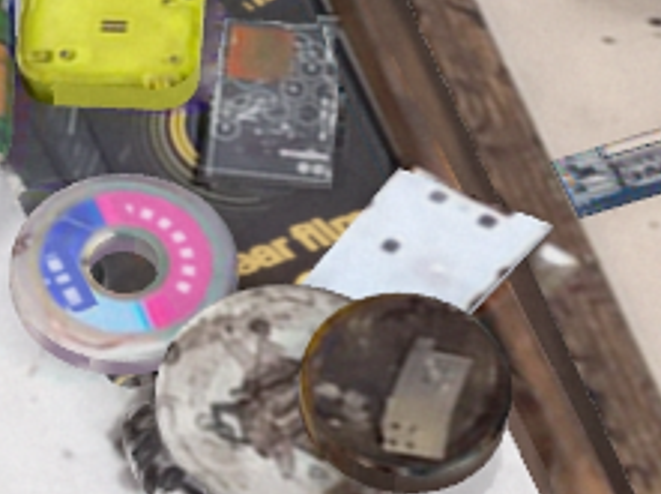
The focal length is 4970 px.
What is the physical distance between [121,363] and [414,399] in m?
0.079

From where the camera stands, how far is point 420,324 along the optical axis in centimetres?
122.5

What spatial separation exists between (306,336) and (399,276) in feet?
0.124

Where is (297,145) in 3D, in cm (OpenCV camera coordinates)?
(-0.9, -2.6, 128.6)

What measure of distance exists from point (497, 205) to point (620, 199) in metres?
0.038

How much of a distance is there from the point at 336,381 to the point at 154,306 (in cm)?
6.1

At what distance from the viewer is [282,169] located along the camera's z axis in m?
1.281

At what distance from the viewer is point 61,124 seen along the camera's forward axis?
1.289 meters

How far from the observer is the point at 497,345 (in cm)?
122.4

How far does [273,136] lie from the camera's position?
1287 mm

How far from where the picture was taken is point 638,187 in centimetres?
128.6

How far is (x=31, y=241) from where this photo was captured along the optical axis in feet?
4.129

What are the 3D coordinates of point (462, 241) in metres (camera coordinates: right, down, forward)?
(0.033, -0.002, 1.260)

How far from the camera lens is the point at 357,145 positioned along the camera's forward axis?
1.291 meters
